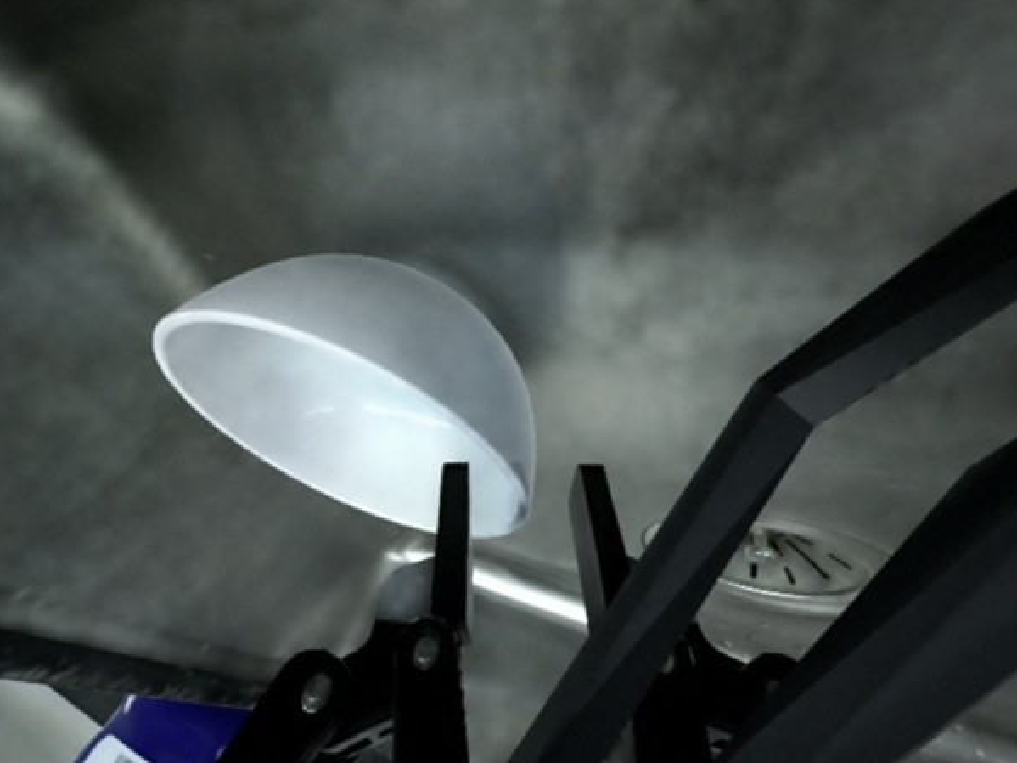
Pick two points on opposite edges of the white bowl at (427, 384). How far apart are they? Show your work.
Actual span ~ 8.6 cm
Edge pixels: (190, 299), (534, 456)
Span in pixels = sqrt((534 - 190)**2 + (456 - 299)**2) = 378 px
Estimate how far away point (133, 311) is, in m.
0.171
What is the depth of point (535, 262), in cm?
11.5
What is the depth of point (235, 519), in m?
0.231
